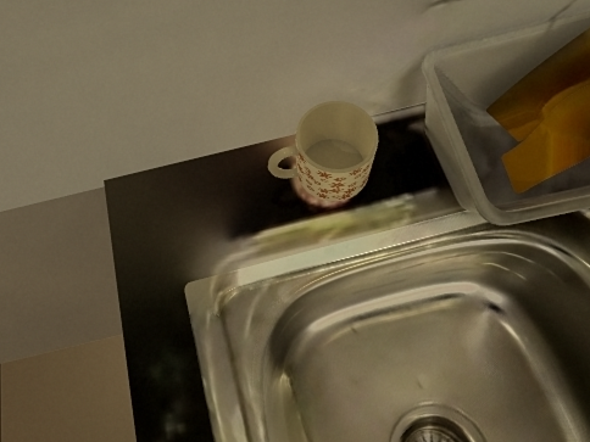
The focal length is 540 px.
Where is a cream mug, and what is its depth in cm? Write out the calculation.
Position in the image: (334, 132)
Opposite edges: (307, 191), (352, 103)
Size in the image = sqrt((352 - 307)**2 + (191 - 103)**2) = 99 px
Real size ~ 10.6 cm
Distance from the camera = focal length * real size / size in the image = 540 * 10.6 / 99 = 57.8 cm
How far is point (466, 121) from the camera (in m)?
0.60
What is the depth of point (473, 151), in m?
0.58
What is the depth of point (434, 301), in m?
0.69
